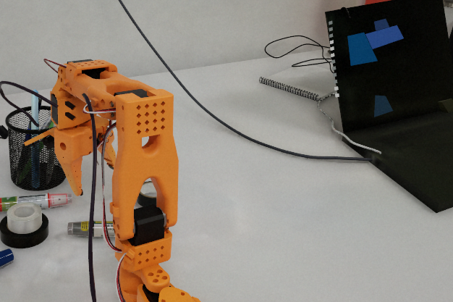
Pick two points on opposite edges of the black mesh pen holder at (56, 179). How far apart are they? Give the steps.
Physical span: about 12.7 cm
Edge pixels: (14, 110), (43, 190)
Span in pixels = sqrt((43 - 14)^2 + (190 - 110)^2) = 85 px
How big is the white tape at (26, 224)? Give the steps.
Physical span: about 4.2 cm
Edge pixels: (7, 217), (41, 217)
Span in pixels = 41 - 7 = 34 px
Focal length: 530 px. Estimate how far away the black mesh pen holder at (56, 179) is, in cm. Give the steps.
Distance = focal length * physical span / span in pixels = 530 * 12.7 / 85 = 79.2 cm
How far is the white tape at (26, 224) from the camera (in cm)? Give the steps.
Distance = focal length * physical span / span in pixels = 530 * 4.2 / 34 = 65.5 cm
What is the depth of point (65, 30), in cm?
113.0
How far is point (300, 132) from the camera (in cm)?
101.4
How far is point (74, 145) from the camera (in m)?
0.62
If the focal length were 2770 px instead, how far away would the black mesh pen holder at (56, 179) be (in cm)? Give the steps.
Distance = focal length * physical span / span in pixels = 2770 * 12.7 / 85 = 413.9 cm
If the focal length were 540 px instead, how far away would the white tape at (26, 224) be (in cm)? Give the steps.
Distance = focal length * physical span / span in pixels = 540 * 4.2 / 34 = 66.7 cm
